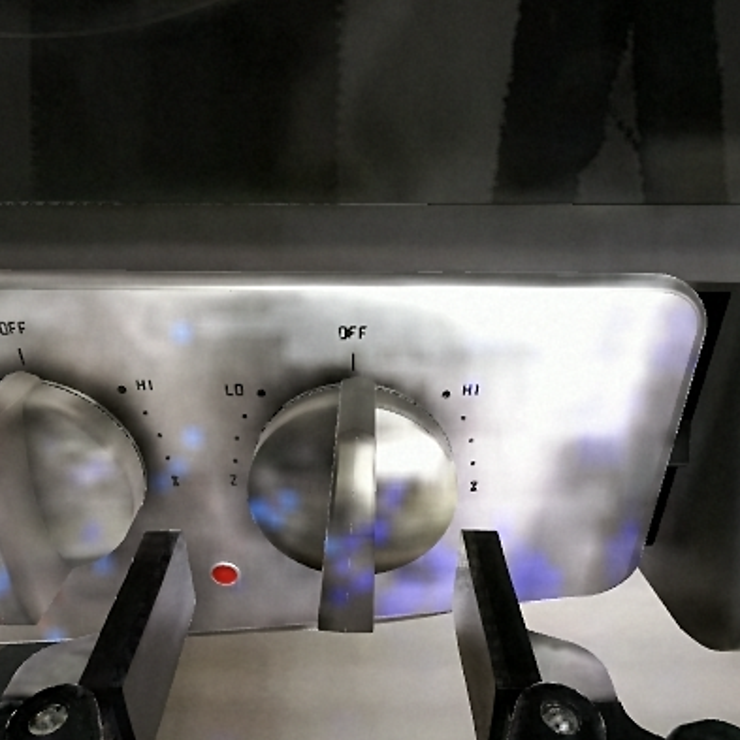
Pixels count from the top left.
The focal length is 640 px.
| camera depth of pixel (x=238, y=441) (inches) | 6.4 |
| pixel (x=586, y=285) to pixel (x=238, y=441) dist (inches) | 3.6 |
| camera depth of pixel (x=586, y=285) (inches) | 5.7 |
